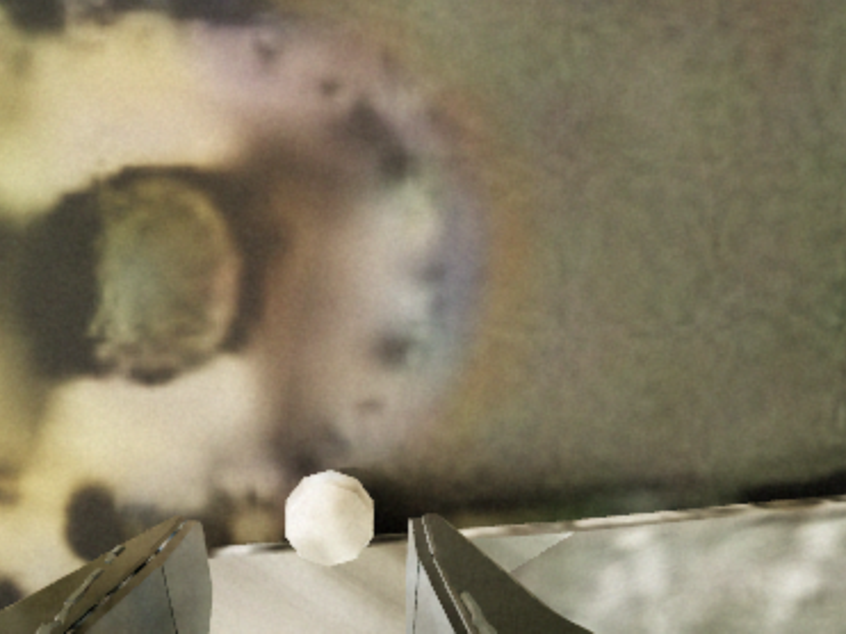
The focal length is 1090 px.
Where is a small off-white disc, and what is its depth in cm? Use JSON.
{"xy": [329, 537], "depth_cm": 11.8}
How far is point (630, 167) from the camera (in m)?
0.118
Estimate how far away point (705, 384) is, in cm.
12.2
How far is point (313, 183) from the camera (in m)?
0.117
